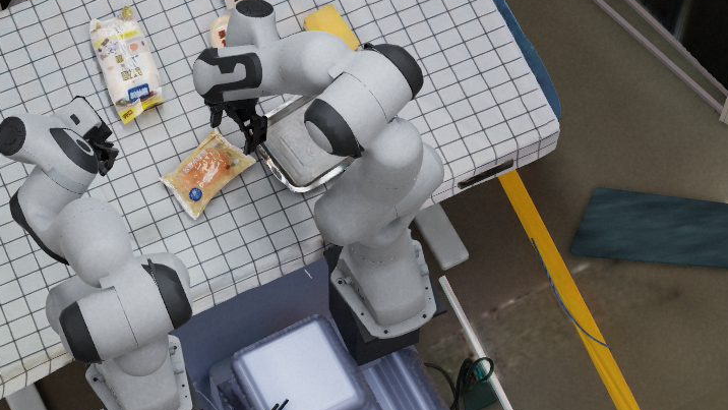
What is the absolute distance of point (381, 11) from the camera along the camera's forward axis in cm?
460.7

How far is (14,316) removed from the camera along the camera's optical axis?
433.6 centimetres

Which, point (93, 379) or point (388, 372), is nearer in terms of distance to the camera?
point (93, 379)

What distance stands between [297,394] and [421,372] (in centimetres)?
48.4

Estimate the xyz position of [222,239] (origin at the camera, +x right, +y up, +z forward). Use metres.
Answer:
(-0.274, -0.067, 4.404)

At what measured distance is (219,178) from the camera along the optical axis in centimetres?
442.5

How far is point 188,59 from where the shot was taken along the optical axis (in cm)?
455.9

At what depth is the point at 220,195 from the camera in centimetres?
444.1

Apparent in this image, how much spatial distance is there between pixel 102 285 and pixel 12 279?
76.8cm

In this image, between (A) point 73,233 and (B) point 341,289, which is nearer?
(A) point 73,233

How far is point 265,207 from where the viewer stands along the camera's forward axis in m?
4.433

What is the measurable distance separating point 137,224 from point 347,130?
0.818 metres

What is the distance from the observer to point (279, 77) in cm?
388.4

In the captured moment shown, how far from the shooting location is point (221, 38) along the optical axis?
4.524 meters

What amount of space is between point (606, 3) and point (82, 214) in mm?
2054

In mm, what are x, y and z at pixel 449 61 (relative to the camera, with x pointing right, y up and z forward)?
(172, 287, 4564)

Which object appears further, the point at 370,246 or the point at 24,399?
the point at 24,399
